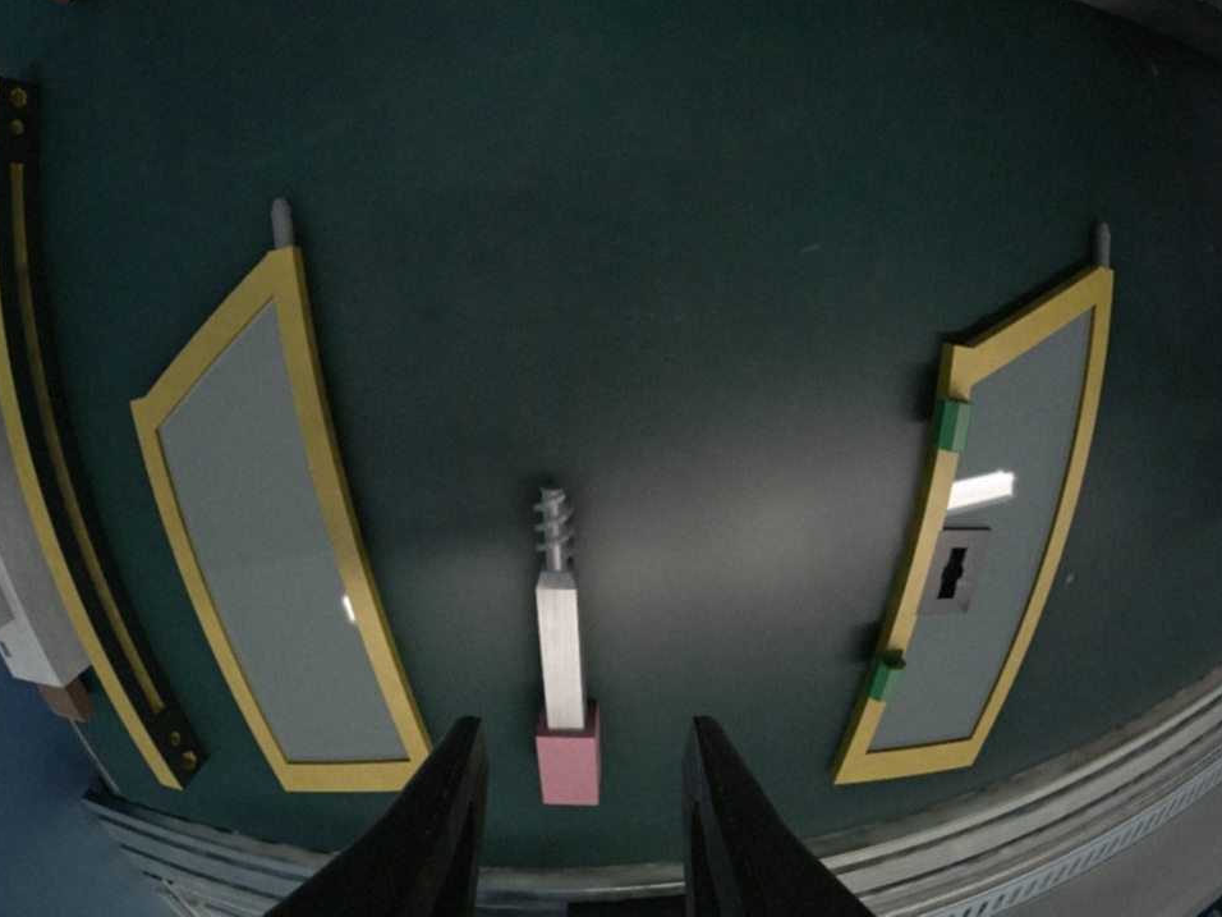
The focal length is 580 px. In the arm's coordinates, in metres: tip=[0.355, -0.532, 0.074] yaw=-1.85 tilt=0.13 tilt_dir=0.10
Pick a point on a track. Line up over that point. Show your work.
Track: pixel (5, 115)
Where the gripper would land: (596, 591)
Error right in the image ≈ -0.199 m
Error up in the image ≈ 0.149 m
Image right, in the arm's axes = (cos(yaw), sin(yaw)) = (cos(-1.85), sin(-1.85)) = (-0.276, -0.961)
Image up, in the arm's axes = (-sin(yaw), cos(yaw)) = (0.961, -0.276)
Move = error right × image right + error up × image up = -0.199 × (-0.276, -0.961) + 0.149 × (0.961, -0.276) = (0.198, 0.150) m
Target = tip + move = (0.355, -0.532) + (0.198, 0.150) = (0.553, -0.382) m
Length of the move = √(0.198² + 0.150²) = 0.248 m
Lined up to begin with (within 0.02 m)? 0.248 ≥ 0.02, so no
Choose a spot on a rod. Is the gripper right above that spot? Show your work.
Rod: pixel (570, 730)
Where the gripper would land: (596, 591)
Error right in the image ≈ -0.005 m
Error up in the image ≈ -0.037 m
Image right, in the arm's axes = (cos(yaw), sin(yaw)) = (cos(-1.85), sin(-1.85)) = (-0.276, -0.961)
Image up, in the arm's axes = (-sin(yaw), cos(yaw)) = (0.961, -0.276)
Move = error right × image right + error up × image up = -0.005 × (-0.276, -0.961) + (-0.037) × (0.961, -0.276) = (-0.034, 0.015) m
Target = tip + move = (0.355, -0.532) + (-0.034, 0.015) = (0.321, -0.517) m
Length of the move = √((-0.034)² + 0.015²) = 0.037 m
Lined up (within 0.02 m)? 0.037 ≥ 0.02, so no
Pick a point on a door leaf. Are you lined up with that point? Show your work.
Door leaf: pixel (1010, 468)
Where the gripper would land: (596, 591)
Error right in the image ≈ 0.110 m
Error up in the image ≈ 0.037 m
Image right, in the arm's axes = (cos(yaw), sin(yaw)) = (cos(-1.85), sin(-1.85)) = (-0.276, -0.961)
Image up, in the arm's axes = (-sin(yaw), cos(yaw)) = (0.961, -0.276)
Move = error right × image right + error up × image up = 0.110 × (-0.276, -0.961) + 0.037 × (0.961, -0.276) = (0.005, -0.116) m
Target = tip + move = (0.355, -0.532) + (0.005, -0.116) = (0.360, -0.648) m
Length of the move = √(0.005² + (-0.116)²) = 0.116 m
Lined up (within 0.02 m)? 0.116 ≥ 0.02, so no
